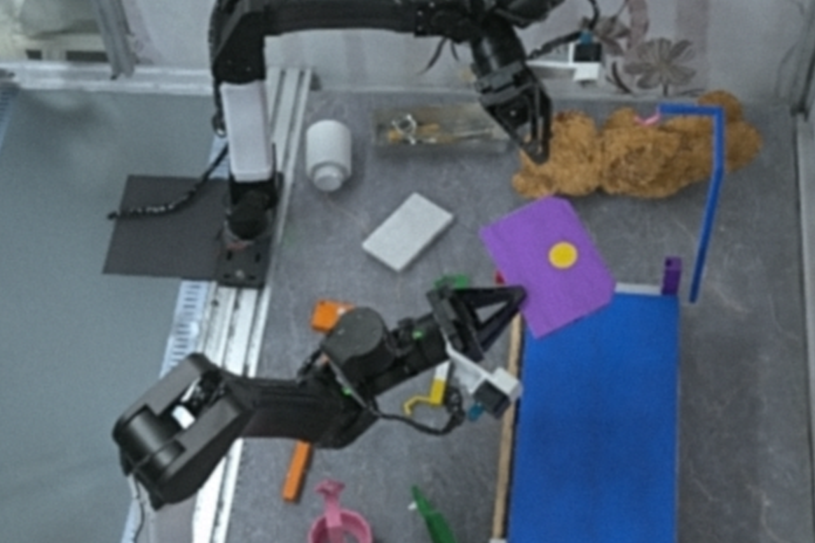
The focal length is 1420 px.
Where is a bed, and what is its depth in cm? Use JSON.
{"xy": [604, 446], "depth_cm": 167.7}
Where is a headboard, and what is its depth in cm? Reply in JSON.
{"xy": [550, 243], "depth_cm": 160.3}
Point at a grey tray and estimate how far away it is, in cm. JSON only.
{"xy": [451, 117], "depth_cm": 211.4}
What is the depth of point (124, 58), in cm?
221.6
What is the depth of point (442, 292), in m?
1.575
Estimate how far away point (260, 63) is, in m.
1.702
